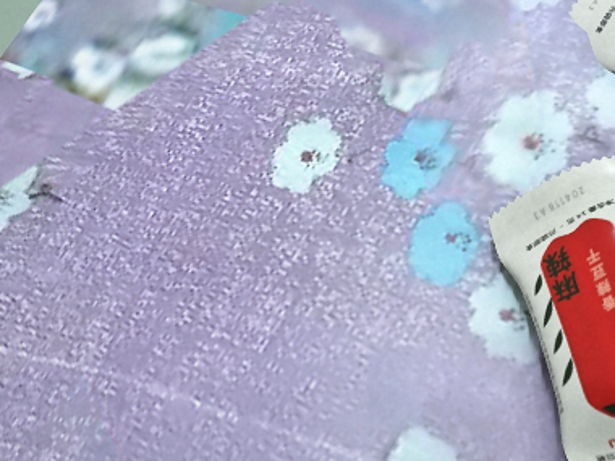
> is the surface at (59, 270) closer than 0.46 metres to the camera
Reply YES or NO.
YES
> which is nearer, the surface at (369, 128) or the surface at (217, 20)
the surface at (369, 128)
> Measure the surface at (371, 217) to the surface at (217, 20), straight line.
0.093 metres
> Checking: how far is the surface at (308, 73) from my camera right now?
0.281 metres
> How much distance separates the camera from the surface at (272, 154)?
0.273 metres
